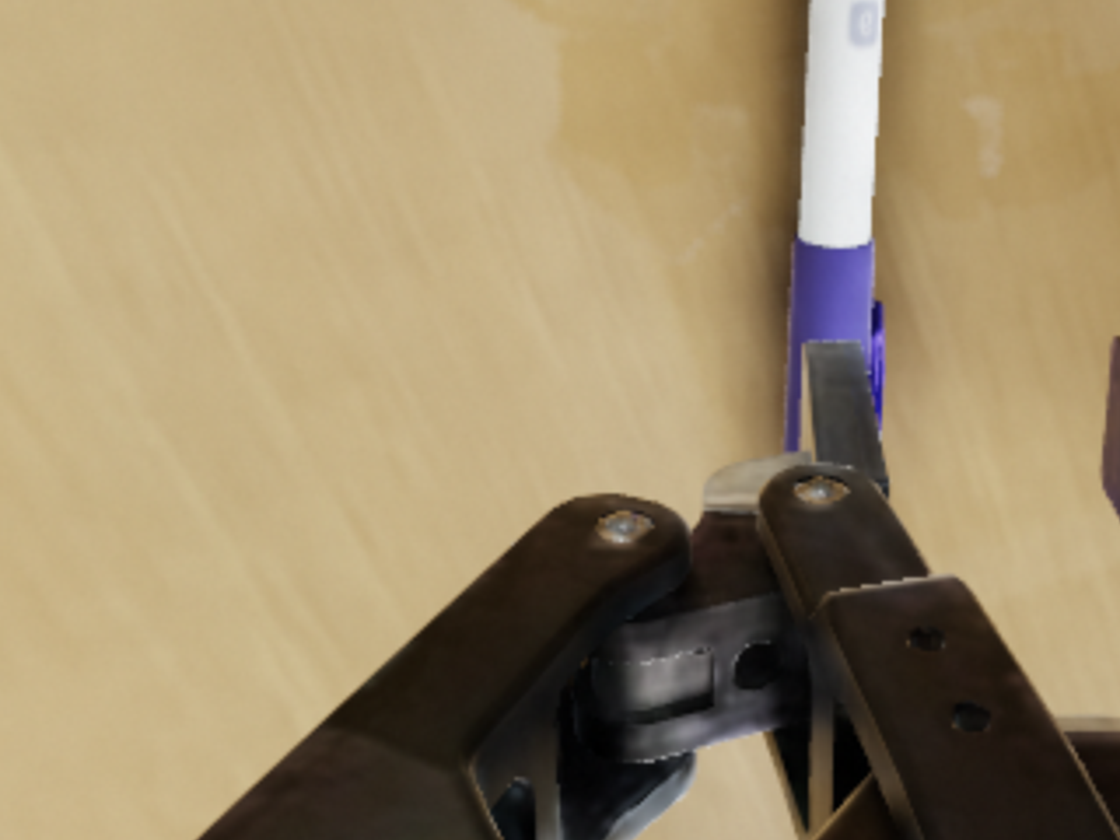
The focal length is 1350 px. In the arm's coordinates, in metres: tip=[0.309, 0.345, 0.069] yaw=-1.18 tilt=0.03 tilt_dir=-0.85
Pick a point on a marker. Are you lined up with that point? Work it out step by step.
Marker: pixel (834, 19)
Spot straight below the gripper: (911, 264)
Error right in the image ≈ -0.015 m
Error up in the image ≈ 0.042 m
Image right, in the arm's axes = (cos(yaw), sin(yaw)) = (cos(-1.18), sin(-1.18)) = (0.381, -0.925)
Image up, in the arm's axes = (-sin(yaw), cos(yaw)) = (0.925, 0.381)
Move = error right × image right + error up × image up = -0.015 × (0.381, -0.925) + 0.042 × (0.925, 0.381) = (0.033, 0.030) m
Target = tip + move = (0.309, 0.345) + (0.033, 0.030) = (0.342, 0.375) m
Distance to move = √(0.033² + 0.030²) = 0.045 m
Lined up (within 0.02 m)? 0.045 ≥ 0.02, so no
